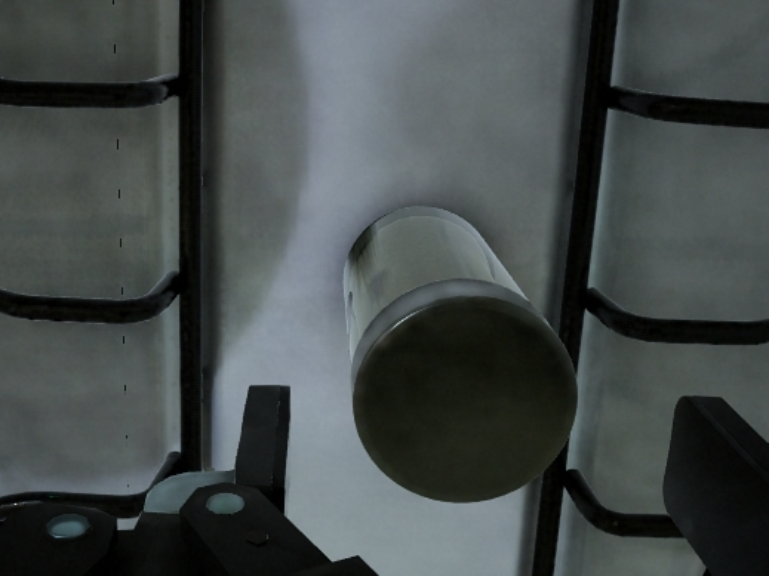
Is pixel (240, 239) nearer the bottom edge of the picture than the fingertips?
no
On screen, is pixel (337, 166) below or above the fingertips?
above
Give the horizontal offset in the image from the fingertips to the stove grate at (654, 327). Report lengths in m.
right by 0.062 metres
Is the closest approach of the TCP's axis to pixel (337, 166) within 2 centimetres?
no
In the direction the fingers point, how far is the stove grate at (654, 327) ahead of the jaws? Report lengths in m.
about 0.078 metres
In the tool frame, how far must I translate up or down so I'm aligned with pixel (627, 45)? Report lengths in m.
up by 0.061 metres
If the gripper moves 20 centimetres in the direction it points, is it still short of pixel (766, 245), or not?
no
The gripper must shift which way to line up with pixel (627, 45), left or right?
right
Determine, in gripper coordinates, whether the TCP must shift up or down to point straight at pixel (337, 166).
up
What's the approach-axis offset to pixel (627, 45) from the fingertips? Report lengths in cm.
about 13.0 centimetres
